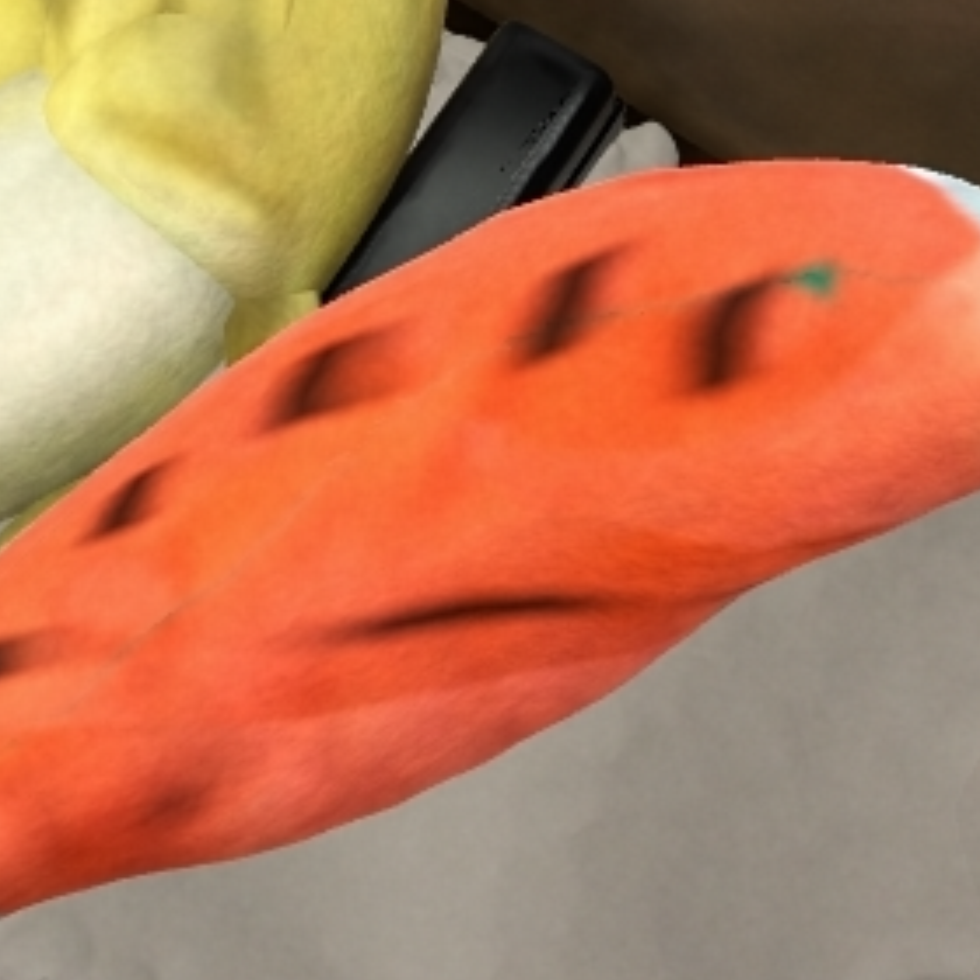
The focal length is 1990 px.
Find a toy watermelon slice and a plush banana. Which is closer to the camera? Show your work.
Toy watermelon slice: at (106, 677), depth ≈ 19.4 cm
Plush banana: at (243, 117), depth ≈ 23.2 cm
Depths: 19.4 < 23.2
Closer to the camera: toy watermelon slice
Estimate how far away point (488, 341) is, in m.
0.205
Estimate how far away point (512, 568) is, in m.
0.202
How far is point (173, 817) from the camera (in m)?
0.198
